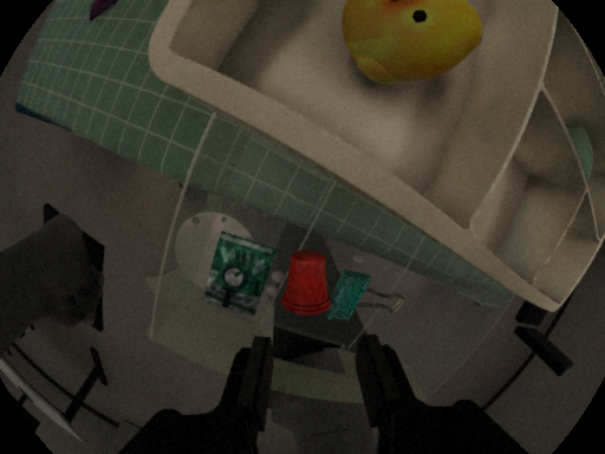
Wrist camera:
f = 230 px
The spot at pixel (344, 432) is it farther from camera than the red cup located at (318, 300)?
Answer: yes
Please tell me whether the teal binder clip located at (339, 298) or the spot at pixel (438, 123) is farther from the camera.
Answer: teal binder clip located at (339, 298)
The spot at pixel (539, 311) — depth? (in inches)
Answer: 29.9
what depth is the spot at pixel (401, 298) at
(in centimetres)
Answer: 15.7
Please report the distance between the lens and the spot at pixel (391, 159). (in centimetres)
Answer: 7.1
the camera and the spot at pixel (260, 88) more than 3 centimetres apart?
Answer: yes
